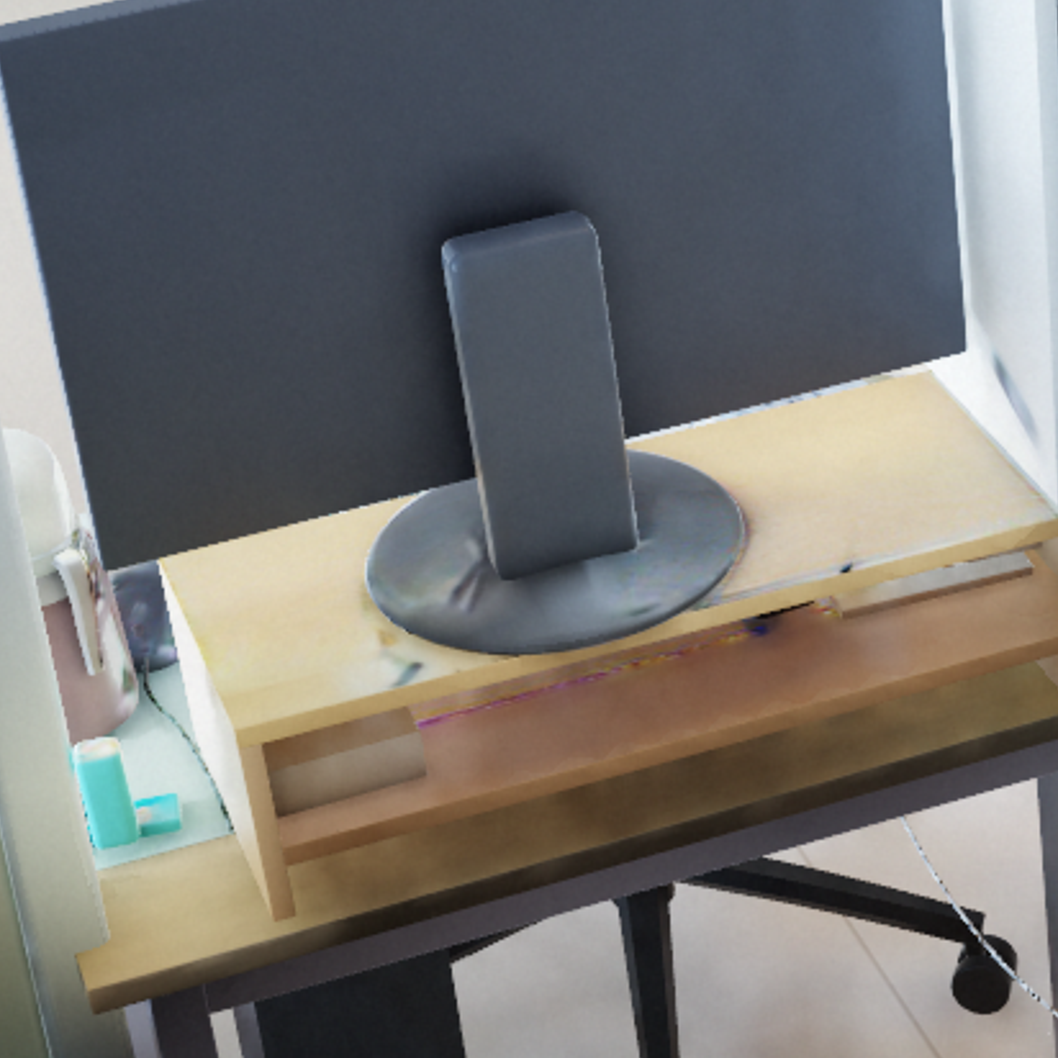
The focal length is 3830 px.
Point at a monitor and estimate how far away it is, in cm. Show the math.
Pixel: (715, 242)
Edge pixels: (49, 333), (962, 268)
Span in pixels = sqrt((962 - 49)^2 + (333 - 268)^2) = 915 px
Real span: about 49.8 cm
Depth = focal length * real span / span in pixels = 3830 * 49.8 / 915 = 208.5 cm
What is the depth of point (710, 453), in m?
2.192
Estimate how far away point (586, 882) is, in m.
2.123
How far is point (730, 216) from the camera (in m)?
2.051
